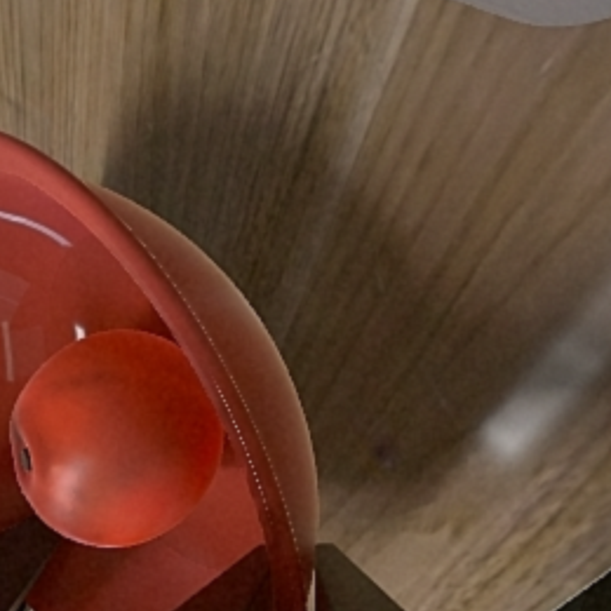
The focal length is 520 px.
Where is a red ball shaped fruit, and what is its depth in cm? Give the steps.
Location: (102, 400)
Edges: (66, 345), (161, 535)
Size in pixels = sqrt((161 - 66)^2 + (535 - 345)^2) = 212 px
Real size ≈ 5.4 cm
Distance = focal length * real size / size in pixels = 520 * 5.4 / 212 = 13.2 cm
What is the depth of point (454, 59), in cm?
11.3
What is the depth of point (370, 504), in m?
0.173
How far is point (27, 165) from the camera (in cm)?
9.0
